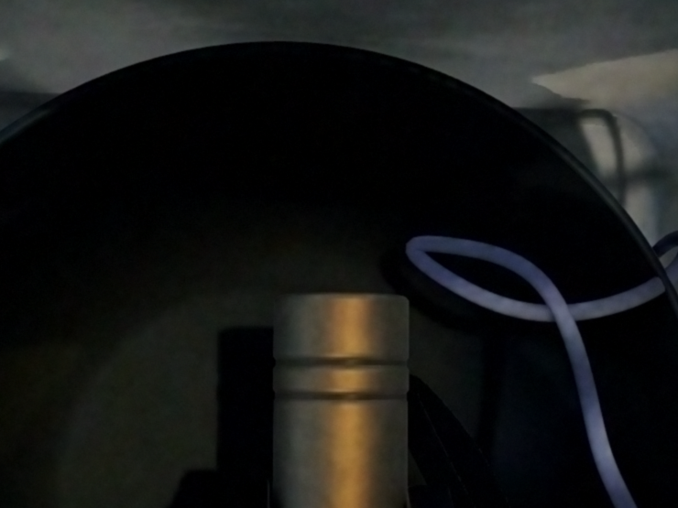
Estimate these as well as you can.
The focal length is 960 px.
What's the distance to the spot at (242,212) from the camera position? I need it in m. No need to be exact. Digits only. 0.22
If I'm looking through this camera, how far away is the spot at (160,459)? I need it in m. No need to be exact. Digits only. 0.22
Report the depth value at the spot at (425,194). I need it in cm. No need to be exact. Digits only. 22
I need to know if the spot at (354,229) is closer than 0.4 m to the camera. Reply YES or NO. YES.
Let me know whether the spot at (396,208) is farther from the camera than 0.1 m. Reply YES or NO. YES.
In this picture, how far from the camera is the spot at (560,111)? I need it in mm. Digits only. 264
